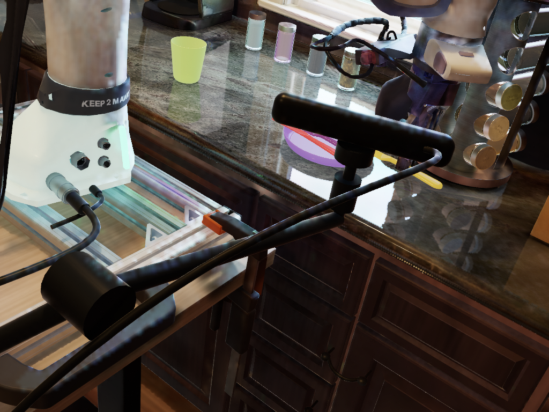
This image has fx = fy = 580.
d_depth(the spice jar at pixel [510, 100], the surface at [135, 322]) - 10.6 in
the red knife at pixel [324, 147] vs the surface at [474, 16] nearer camera - The surface at [474, 16]
proximity winner the surface at [78, 107] vs the yellow green cup at pixel [190, 56] - The surface at [78, 107]
the surface at [52, 72] camera range - 31.5 in
farther of the surface at [415, 145] and the surface at [408, 57] - The surface at [408, 57]
estimated depth of the surface at [99, 369] - 24.8 in
point-to-point distance the surface at [135, 322]–the yellow green cup at pixel [190, 56] - 27.5 in
